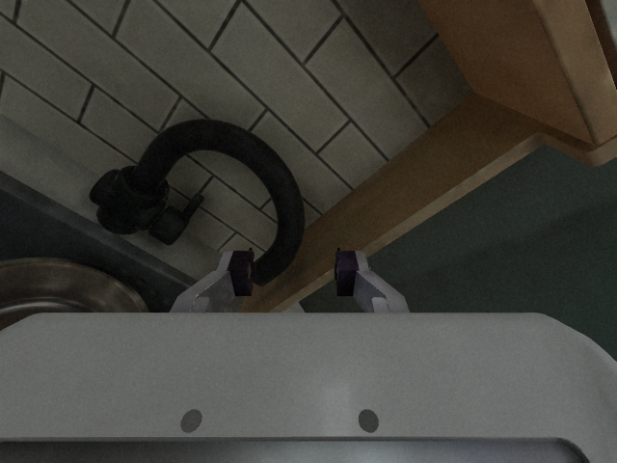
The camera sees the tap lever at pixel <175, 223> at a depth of 221 mm.
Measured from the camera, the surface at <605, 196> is 245 mm away.
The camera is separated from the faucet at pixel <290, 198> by 178 mm.
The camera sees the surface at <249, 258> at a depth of 136 mm.
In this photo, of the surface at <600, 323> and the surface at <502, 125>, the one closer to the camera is the surface at <502, 125>.
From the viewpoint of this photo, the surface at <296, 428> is 68 mm away.
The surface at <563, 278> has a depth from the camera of 304 mm.
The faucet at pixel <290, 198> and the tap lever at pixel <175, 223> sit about 106 mm from each other.
